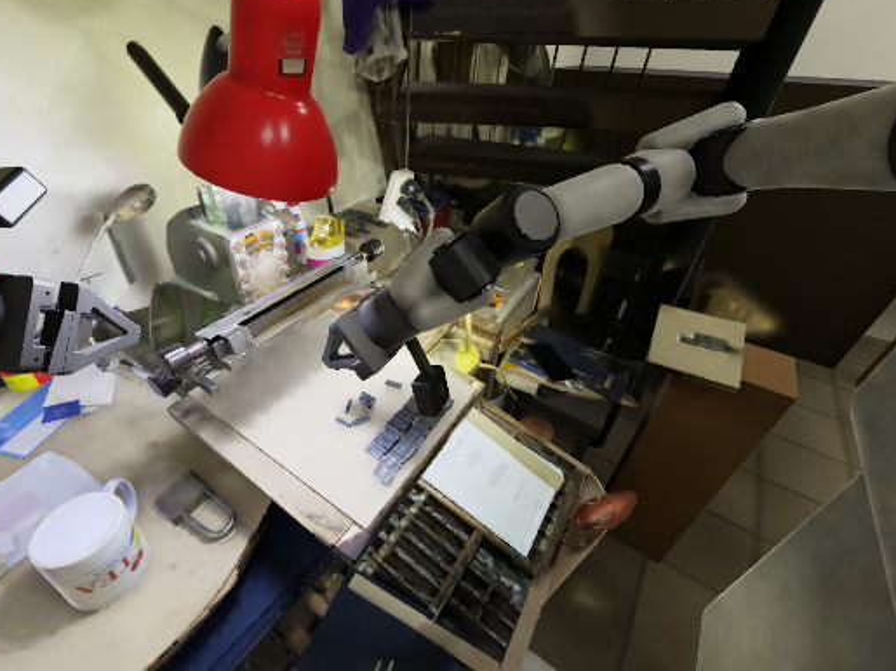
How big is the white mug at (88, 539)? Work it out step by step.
True span ≈ 12.6 cm
Opposite edges: (69, 500), (119, 599)
Span in the image = sqrt((119 - 69)^2 + (599 - 500)^2) = 111 px
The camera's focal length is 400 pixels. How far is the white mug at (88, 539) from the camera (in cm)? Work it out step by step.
Distance = focal length * true span / span in the image = 400 * 12.6 / 111 = 45.4 cm
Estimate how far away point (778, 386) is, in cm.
91.9
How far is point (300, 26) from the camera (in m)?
0.25
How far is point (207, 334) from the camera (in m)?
0.44
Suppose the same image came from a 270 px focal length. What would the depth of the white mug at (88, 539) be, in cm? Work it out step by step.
Distance = focal length * true span / span in the image = 270 * 12.6 / 111 = 30.6 cm
